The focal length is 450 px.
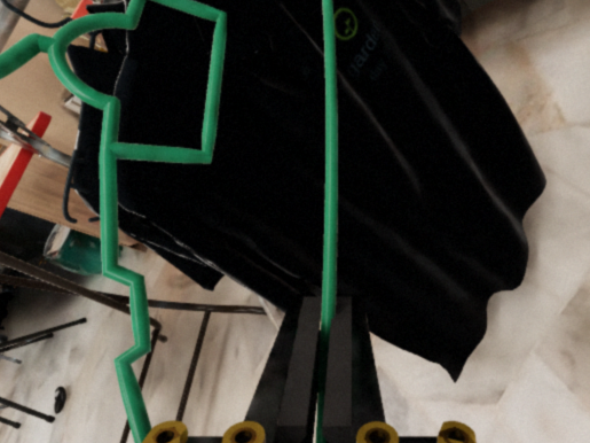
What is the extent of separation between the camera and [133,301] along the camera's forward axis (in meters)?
0.150

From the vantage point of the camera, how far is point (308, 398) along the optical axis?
0.420ft

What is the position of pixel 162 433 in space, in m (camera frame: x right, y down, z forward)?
(-0.031, 0.050, 0.114)

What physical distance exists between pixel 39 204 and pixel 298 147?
5.392 feet

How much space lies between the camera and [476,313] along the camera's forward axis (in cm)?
71.8

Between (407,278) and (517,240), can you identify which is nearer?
(407,278)

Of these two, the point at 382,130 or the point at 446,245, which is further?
the point at 446,245

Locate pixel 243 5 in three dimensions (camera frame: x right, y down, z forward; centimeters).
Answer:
(-4.6, -20.0, 41.1)

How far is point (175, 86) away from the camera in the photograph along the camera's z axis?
0.408 metres

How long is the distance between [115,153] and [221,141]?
281mm

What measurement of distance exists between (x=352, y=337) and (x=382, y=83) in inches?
16.86

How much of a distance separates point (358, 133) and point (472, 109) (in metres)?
0.231

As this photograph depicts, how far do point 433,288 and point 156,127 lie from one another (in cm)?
43.3

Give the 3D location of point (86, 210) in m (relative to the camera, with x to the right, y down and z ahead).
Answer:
(-0.774, -0.048, 1.808)

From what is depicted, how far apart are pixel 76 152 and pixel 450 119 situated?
1.557 ft

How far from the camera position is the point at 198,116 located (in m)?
0.423

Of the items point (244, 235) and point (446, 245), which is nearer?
point (244, 235)

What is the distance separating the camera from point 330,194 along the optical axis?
0.595 feet

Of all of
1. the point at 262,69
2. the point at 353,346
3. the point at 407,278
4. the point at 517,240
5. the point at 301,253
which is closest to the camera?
the point at 353,346

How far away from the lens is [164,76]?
1.318ft

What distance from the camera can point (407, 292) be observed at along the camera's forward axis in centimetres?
62.8

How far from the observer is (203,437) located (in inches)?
4.61

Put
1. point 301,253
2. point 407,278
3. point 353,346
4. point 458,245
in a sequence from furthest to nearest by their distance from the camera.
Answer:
1. point 458,245
2. point 407,278
3. point 301,253
4. point 353,346
